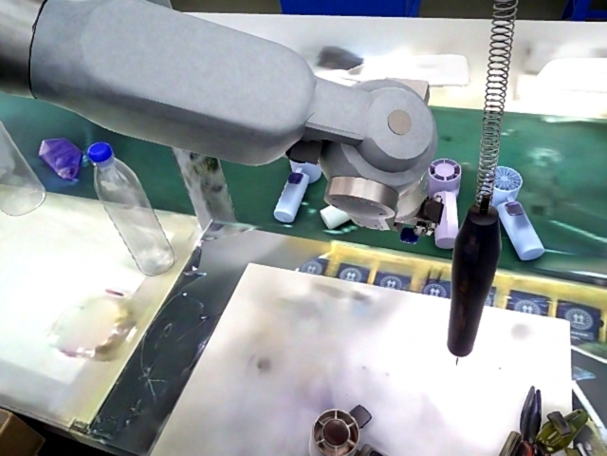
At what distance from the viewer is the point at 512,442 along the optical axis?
1.841 ft

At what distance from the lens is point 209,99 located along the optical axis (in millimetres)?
329

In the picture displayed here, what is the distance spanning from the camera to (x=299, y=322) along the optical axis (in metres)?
0.722

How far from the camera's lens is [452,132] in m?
0.977

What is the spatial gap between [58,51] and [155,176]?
0.699 metres

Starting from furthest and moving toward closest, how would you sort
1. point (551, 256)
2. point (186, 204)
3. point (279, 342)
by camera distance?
point (186, 204) → point (551, 256) → point (279, 342)

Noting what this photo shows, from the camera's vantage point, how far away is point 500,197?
78.5cm

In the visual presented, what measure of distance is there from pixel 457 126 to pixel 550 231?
0.299m

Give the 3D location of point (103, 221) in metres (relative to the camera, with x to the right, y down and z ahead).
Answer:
(-0.362, -0.011, 0.920)

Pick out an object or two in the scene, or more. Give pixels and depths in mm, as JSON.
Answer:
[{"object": "black tapered cylinder", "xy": [476, 237], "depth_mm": 380}, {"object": "fan", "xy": [292, 193], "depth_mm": 862}, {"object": "small water bottle", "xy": [117, 195], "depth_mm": 683}, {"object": "pliers", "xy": [532, 421], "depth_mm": 574}]

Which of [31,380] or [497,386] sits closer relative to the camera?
[497,386]

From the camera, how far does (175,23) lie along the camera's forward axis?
0.328 m

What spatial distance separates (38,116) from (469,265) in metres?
1.162

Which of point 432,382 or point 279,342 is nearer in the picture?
point 432,382

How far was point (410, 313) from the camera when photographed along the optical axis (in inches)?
27.91

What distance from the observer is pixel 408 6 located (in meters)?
2.029

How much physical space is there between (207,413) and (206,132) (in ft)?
1.404

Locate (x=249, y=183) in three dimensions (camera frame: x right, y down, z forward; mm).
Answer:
(-100, -82, 949)
